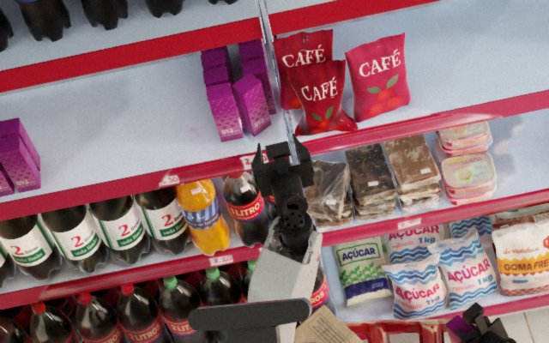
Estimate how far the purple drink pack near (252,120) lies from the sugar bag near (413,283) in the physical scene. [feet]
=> 2.3 feet
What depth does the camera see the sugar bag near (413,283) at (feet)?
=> 9.0 feet
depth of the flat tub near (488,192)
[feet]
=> 8.2 feet
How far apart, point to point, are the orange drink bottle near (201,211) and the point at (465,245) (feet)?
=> 2.4 feet
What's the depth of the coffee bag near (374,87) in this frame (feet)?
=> 7.3 feet
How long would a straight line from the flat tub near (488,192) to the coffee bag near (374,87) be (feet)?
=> 1.5 feet
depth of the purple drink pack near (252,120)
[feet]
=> 7.5 feet
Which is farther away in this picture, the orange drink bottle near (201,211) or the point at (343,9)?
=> the orange drink bottle near (201,211)
